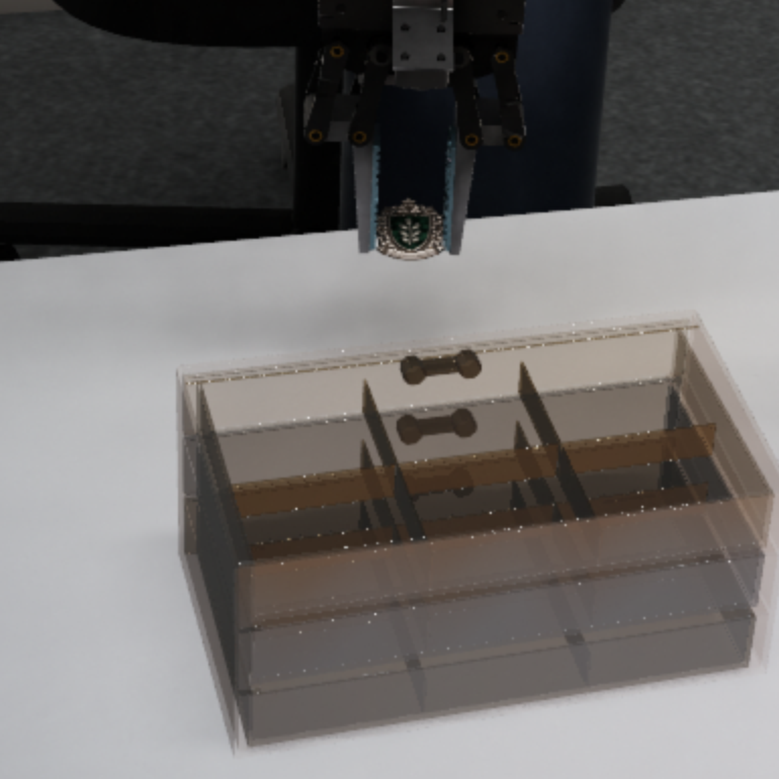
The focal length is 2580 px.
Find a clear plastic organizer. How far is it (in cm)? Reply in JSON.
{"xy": [322, 603], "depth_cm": 100.9}
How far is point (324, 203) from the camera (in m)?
2.265
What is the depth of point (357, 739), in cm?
105.4
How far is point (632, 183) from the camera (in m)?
2.664
